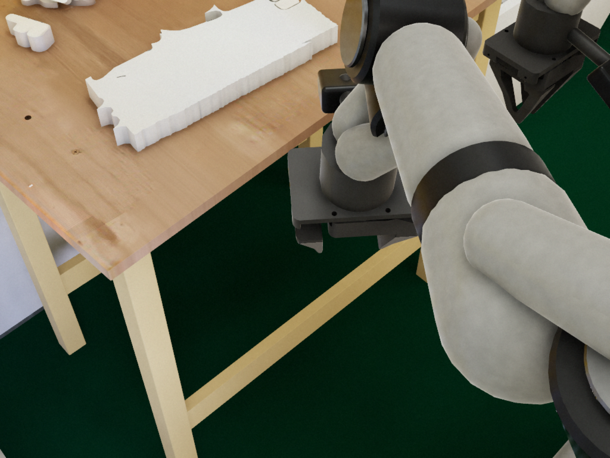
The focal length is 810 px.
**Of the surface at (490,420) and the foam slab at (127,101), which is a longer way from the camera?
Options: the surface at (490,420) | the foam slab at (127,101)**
the surface at (490,420)

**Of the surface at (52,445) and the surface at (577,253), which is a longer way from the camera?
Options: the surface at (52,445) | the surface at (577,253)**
the surface at (52,445)

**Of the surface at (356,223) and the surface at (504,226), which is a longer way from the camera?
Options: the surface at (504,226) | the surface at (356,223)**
the surface at (356,223)

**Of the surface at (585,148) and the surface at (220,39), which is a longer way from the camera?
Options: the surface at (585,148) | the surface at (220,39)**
the surface at (585,148)

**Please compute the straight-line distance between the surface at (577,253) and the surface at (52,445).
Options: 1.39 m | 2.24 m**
1.39 m

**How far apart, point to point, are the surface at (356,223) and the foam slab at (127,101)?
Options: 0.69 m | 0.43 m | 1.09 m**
0.43 m

